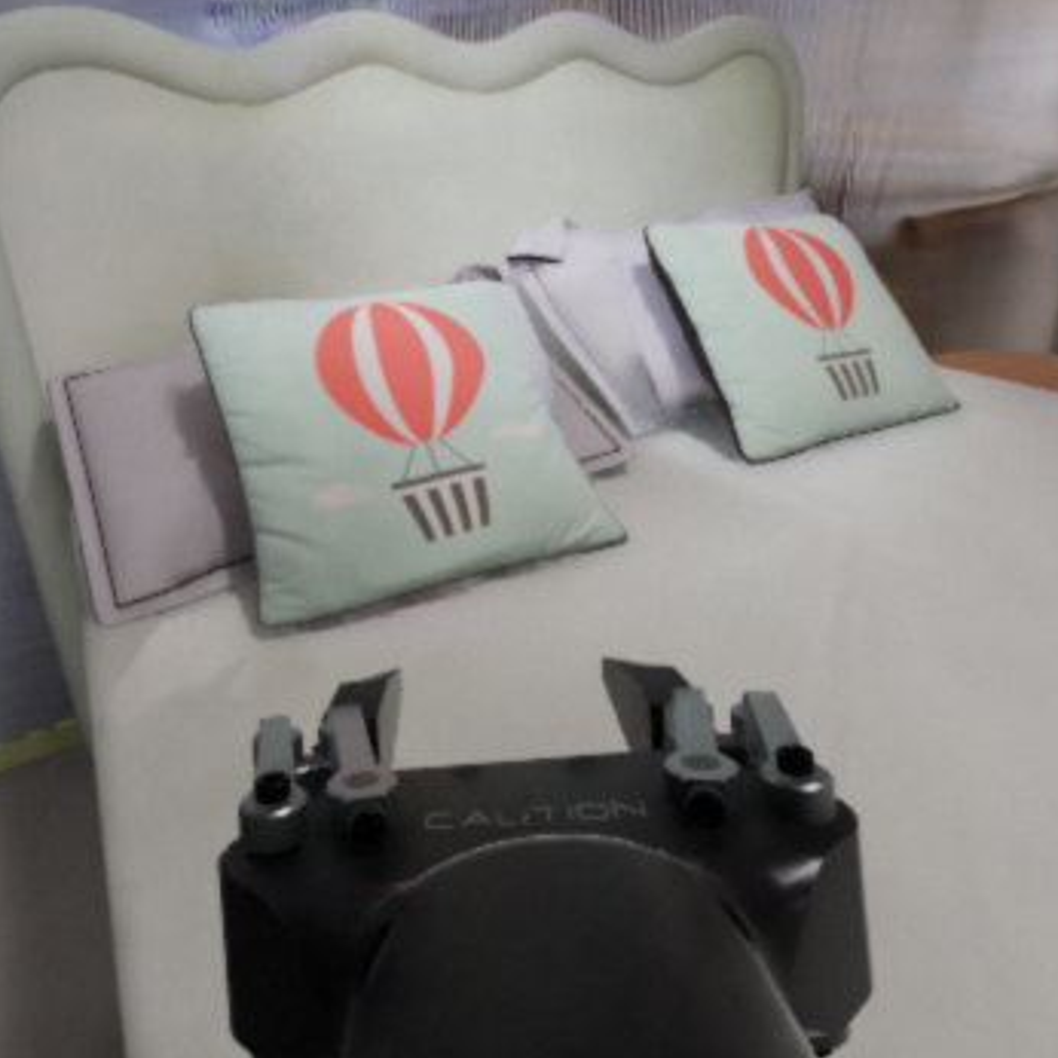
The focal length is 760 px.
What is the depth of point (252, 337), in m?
0.890
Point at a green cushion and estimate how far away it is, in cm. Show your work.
Location: (765, 298)
Endpoints: (755, 223), (851, 437)
Size in pixels = sqrt((851 - 755)**2 + (437 - 223)**2) = 235 px
Real size ~ 37.5 cm
Distance = focal length * real size / size in pixels = 760 * 37.5 / 235 = 121.3 cm
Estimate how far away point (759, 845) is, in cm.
10.3
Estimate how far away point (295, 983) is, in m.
0.097
